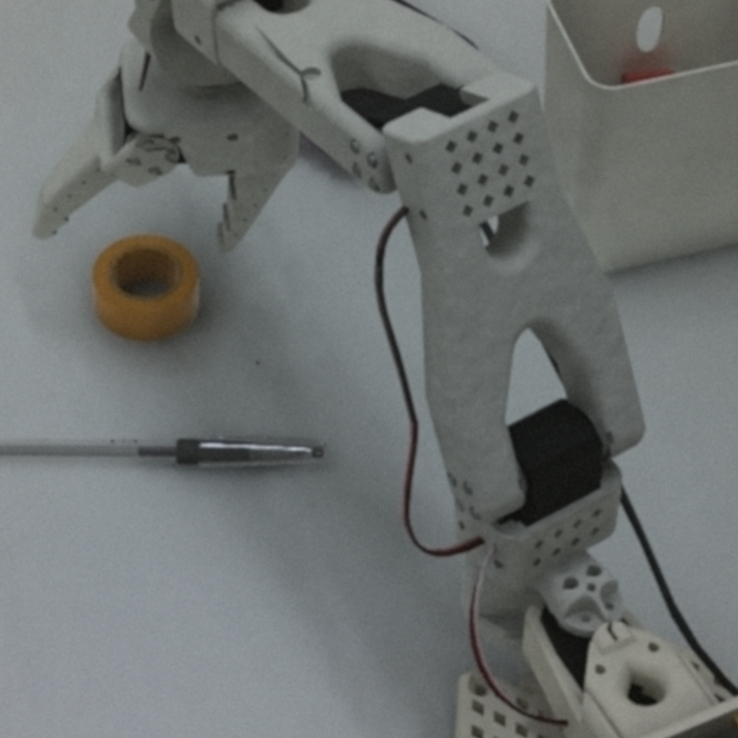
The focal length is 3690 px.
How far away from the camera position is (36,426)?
1.413 metres

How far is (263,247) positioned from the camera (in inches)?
58.18

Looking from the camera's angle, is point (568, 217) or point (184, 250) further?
point (184, 250)

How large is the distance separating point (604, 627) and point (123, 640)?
0.192 metres

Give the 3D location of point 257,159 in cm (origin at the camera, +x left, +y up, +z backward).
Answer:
(4.1, 7.8, -137.1)

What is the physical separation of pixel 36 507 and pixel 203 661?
96 millimetres

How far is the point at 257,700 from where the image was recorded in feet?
4.367

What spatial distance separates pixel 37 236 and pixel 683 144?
0.251 meters

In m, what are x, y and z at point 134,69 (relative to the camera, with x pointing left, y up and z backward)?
(0.087, 0.111, -1.364)

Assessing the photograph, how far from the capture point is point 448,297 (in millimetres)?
1201

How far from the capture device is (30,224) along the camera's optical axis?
148.2 centimetres

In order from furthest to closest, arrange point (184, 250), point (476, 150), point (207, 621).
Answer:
point (184, 250), point (207, 621), point (476, 150)

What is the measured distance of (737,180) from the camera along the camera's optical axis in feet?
4.769

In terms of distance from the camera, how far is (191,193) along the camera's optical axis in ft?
4.909

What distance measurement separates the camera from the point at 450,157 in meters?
1.186

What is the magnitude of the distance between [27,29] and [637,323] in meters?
0.297

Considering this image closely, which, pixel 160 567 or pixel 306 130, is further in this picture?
pixel 160 567
